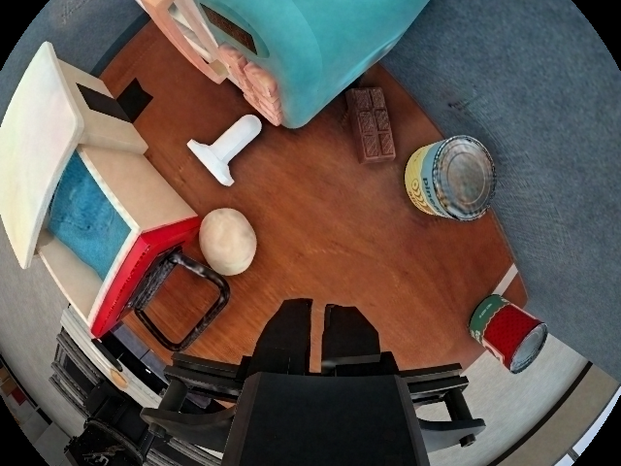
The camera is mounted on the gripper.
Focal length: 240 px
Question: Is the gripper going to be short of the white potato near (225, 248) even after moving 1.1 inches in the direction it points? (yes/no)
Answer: yes

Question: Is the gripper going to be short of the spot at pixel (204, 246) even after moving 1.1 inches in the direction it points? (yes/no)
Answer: yes

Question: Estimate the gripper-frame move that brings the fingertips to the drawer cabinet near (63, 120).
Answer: left 6.2 inches, up 4.3 inches, forward 0.5 inches

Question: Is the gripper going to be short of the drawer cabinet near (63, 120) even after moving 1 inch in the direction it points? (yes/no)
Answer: no

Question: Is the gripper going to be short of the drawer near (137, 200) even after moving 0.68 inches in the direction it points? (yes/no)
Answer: yes

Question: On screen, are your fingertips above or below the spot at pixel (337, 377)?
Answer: above

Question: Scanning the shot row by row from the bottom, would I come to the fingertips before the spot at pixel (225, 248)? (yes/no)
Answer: yes

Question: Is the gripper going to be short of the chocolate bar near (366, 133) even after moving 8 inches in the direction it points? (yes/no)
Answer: no

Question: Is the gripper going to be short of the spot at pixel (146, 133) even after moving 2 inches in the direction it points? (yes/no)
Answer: yes

